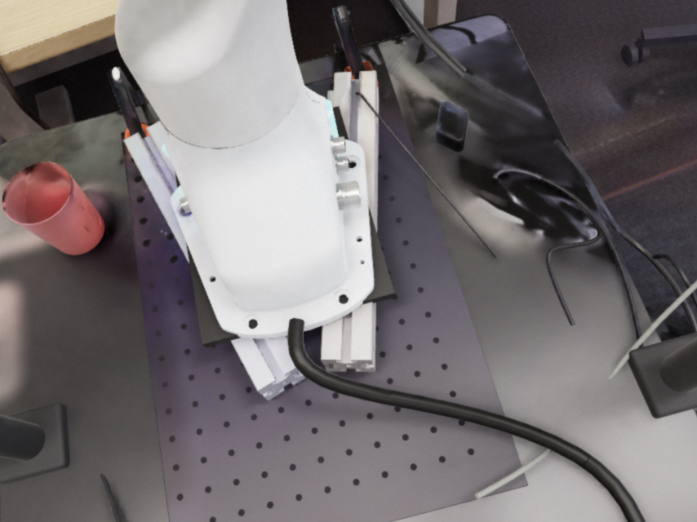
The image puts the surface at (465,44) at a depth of 72 cm.
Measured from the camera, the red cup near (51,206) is 65 cm away.
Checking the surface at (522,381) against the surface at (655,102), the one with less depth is the surface at (522,381).
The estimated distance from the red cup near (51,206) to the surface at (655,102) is 145 cm.
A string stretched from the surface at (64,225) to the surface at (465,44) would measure 47 cm.
